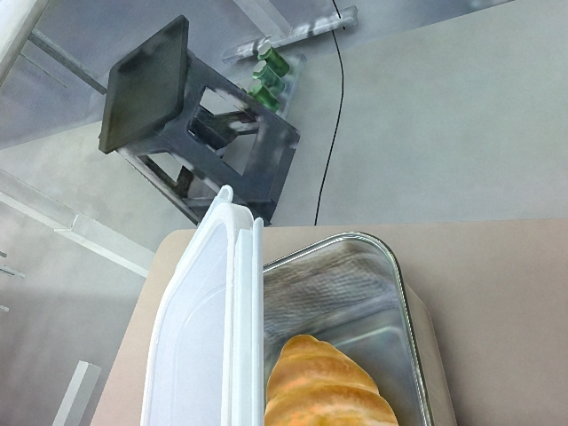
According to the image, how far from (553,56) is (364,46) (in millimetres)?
604

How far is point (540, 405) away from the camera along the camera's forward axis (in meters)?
0.24

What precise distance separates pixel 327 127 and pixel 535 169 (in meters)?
0.65

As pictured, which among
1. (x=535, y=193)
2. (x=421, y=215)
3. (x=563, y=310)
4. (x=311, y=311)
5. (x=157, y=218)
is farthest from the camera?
(x=157, y=218)

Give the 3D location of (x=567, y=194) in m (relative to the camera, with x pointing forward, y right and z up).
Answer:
(1.182, 0.574, 0.037)

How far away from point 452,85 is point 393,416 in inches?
54.36

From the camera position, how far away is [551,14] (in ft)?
4.68

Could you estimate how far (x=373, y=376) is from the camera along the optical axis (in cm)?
28.8

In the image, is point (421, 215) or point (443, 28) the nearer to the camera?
point (421, 215)

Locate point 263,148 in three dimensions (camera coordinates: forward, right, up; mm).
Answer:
(1675, -60, 185)

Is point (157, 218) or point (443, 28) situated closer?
point (443, 28)

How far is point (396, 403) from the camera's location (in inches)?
10.81

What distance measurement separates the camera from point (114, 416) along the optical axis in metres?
0.39

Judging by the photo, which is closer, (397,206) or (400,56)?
(397,206)

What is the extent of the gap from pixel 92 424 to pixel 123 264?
1094 millimetres

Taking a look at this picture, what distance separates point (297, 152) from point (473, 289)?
58.89 inches

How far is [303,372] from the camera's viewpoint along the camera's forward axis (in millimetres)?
269

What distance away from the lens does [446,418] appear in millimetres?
238

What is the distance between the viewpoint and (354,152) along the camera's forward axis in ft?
5.29

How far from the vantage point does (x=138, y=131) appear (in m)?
1.38

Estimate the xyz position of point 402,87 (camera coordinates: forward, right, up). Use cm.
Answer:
(162.0, 32.9, 34.8)

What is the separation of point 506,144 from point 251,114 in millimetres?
691

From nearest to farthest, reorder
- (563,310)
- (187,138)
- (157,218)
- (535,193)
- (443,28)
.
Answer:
(563,310) < (535,193) < (187,138) < (443,28) < (157,218)
